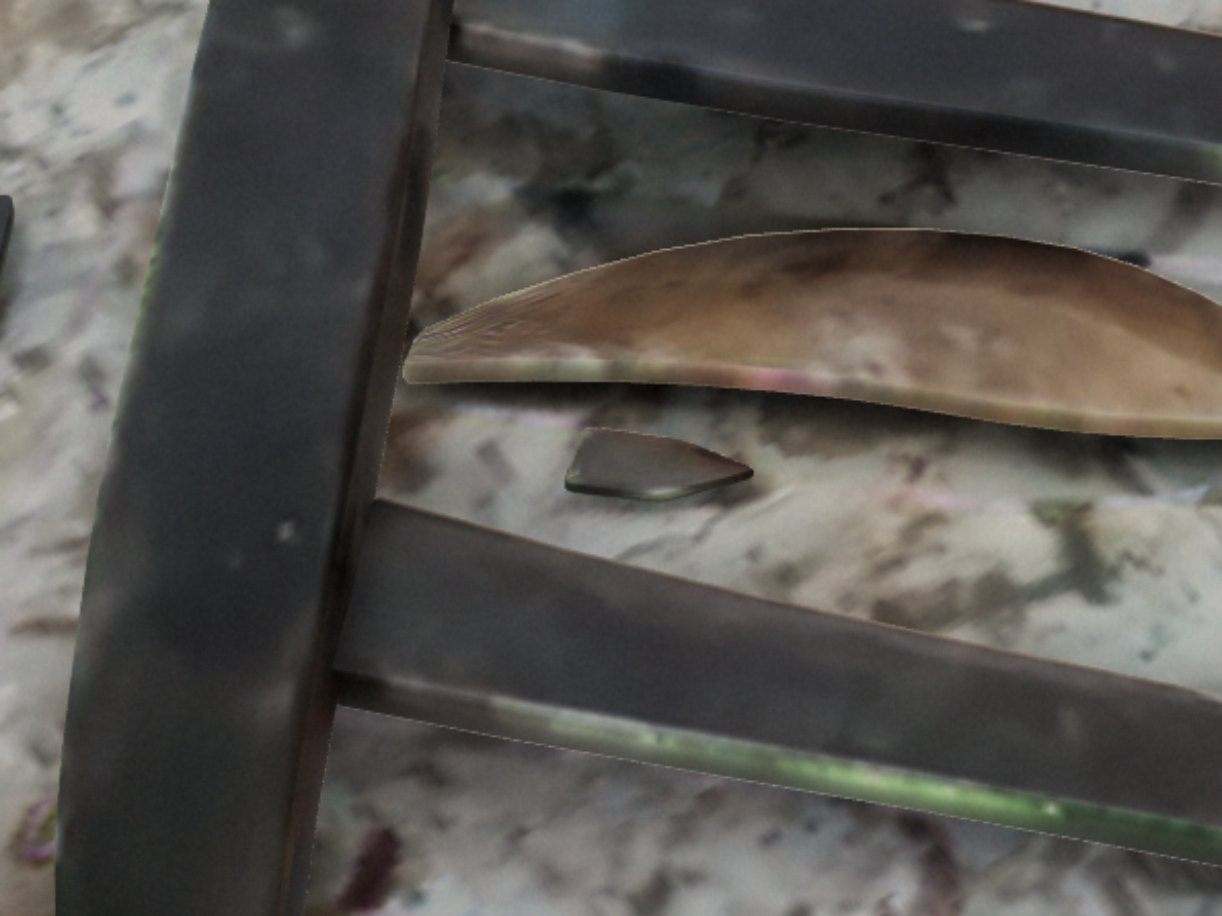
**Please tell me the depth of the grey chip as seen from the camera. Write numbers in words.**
One hundred thirty-three centimetres

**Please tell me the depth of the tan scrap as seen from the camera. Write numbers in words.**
One hundred thirty-four centimetres

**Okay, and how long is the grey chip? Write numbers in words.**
Four centimetres

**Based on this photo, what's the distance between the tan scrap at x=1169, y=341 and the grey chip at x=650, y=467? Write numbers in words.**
Twelve centimetres

